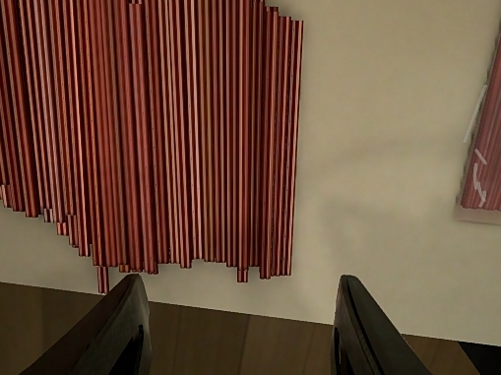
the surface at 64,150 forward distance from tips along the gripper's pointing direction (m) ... 0.10
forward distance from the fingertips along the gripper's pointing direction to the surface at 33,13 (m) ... 0.12
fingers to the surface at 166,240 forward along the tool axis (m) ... 0.09
